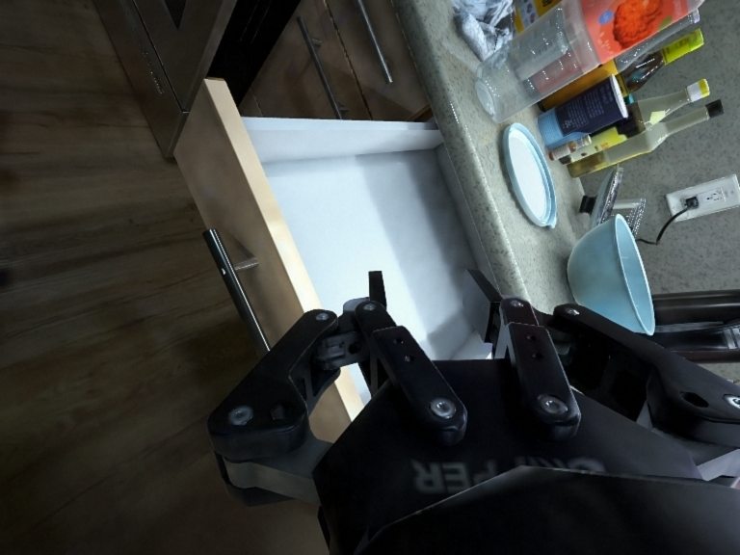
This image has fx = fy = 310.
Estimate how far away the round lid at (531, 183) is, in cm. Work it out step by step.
Physical size ≈ 19.1 cm
Edge pixels: (511, 124), (545, 225)
Size in pixels = √((545 − 511)² + (225 − 124)²) = 107 px
Depth = focal length × physical size / size in pixels = 310 × 19.1 / 107 = 55.3 cm
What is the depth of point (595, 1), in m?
0.36
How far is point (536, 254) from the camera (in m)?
0.52
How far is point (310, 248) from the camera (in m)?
0.38
